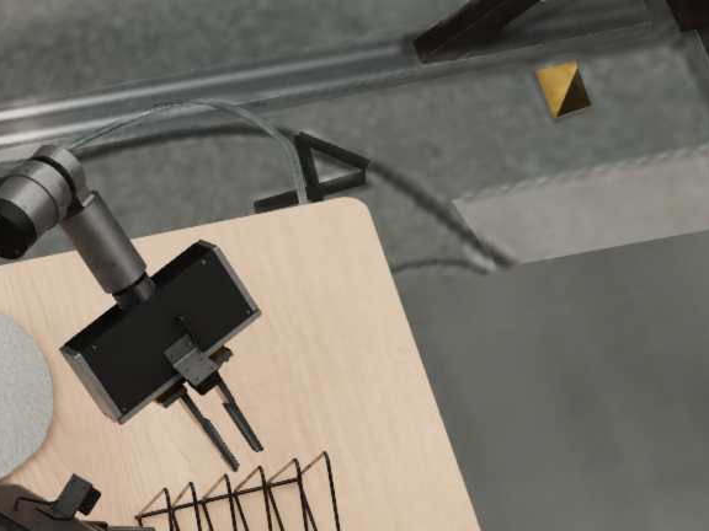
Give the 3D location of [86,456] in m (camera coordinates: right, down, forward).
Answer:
(-0.253, 0.181, 3.055)

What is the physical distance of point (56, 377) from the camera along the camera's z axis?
10.198ft

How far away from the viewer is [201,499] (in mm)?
3029

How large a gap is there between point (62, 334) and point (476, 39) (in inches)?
46.20

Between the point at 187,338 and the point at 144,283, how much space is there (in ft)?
0.21

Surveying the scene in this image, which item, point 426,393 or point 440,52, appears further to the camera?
point 440,52

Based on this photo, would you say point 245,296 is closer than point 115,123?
Yes

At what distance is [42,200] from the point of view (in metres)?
2.71

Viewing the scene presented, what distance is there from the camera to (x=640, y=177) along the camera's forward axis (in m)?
4.11

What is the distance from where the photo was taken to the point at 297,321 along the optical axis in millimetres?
3156

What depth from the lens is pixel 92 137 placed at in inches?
159.67

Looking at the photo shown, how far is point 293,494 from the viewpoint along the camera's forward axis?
3035mm

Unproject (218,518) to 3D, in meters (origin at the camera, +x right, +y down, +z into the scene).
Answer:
(-0.127, 0.236, 3.017)

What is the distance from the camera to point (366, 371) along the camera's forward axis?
3.12 m

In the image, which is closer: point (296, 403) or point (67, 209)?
point (67, 209)

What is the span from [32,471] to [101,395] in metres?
0.28

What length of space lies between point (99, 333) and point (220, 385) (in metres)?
0.13

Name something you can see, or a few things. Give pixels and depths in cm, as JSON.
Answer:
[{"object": "black wire rack", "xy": [299, 478], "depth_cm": 284.5}]
